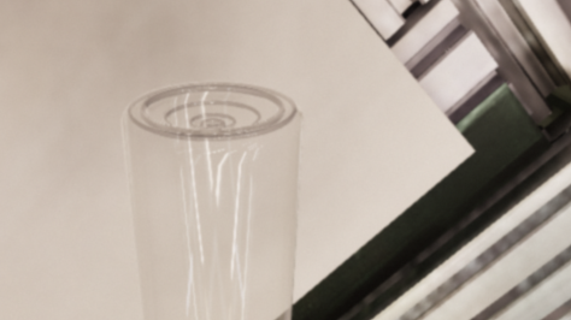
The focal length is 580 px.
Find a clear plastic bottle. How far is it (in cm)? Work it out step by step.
Position in the image: (193, 309)
Edge pixels: (136, 265), (294, 265)
Span in the image = 294 - 136 = 158 px
Actual span: about 5.4 cm
Depth = focal length * actual span / span in the image = 580 * 5.4 / 158 = 19.8 cm
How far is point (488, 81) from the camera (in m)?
0.253
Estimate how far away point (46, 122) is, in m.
0.211
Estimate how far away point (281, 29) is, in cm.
20.4
